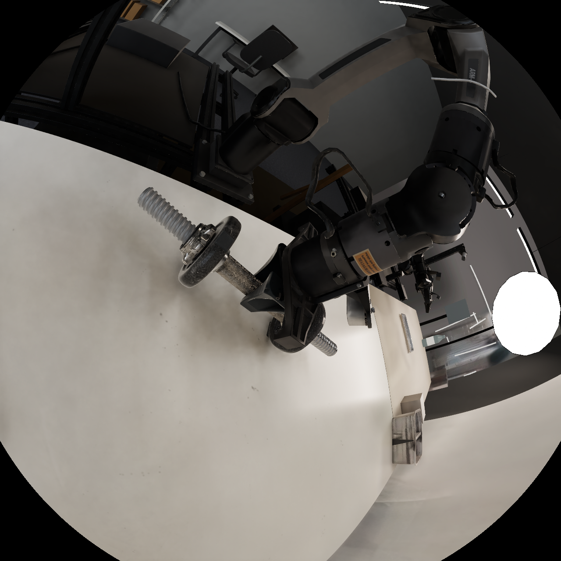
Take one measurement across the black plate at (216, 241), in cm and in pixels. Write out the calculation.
Physical size ≈ 8.7 cm
Edges: (183, 285), (237, 219)
Size in pixels = sqrt((237 - 183)^2 + (285 - 219)^2) = 85 px
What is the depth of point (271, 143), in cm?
28.7
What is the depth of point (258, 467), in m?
0.22
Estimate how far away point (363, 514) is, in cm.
30.9
